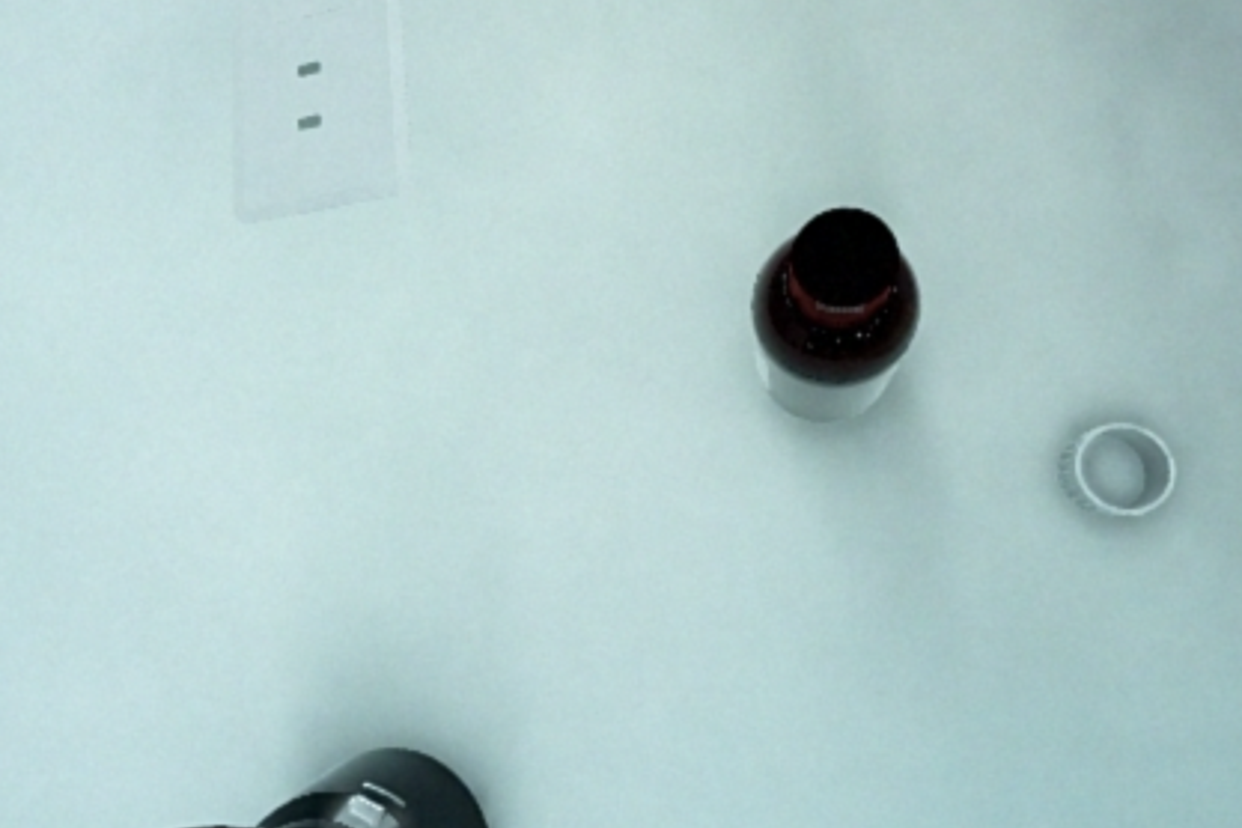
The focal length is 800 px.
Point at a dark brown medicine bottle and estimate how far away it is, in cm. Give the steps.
Position in the image: (841, 269)
Opposite edges: (751, 315), (919, 315)
Size in the image = 919 - 751 = 168 px
True size ≈ 4.5 cm
Depth = focal length × true size / size in the image = 800 × 4.5 / 168 = 21.4 cm
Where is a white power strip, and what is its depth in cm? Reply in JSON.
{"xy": [332, 25], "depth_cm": 37.2}
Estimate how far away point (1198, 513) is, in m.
0.272
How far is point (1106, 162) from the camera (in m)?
0.300
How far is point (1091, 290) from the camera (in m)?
0.292
